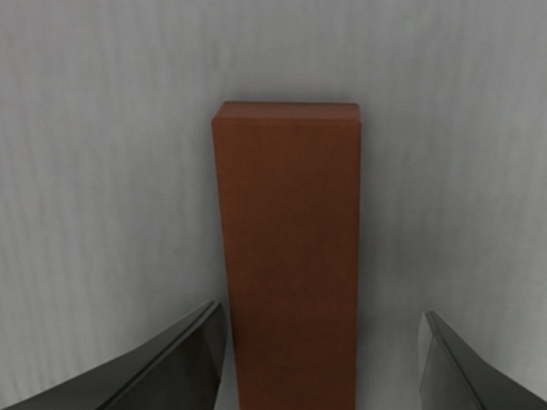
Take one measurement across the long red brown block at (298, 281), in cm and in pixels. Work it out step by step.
Actual size ≈ 2.9 cm
Opposite edges: (226, 281), (358, 281)
Size in pixels = 358 − 226 = 132 px
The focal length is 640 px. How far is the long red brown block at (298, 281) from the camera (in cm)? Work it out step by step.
Distance from the camera = focal length × actual size / size in pixels = 640 × 2.9 / 132 = 14.1 cm
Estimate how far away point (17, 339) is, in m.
0.164
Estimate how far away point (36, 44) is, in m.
0.129
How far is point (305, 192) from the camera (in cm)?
13.0
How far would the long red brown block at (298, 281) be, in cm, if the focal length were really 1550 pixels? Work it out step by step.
Distance from the camera = focal length × actual size / size in pixels = 1550 × 2.9 / 132 = 34.1 cm
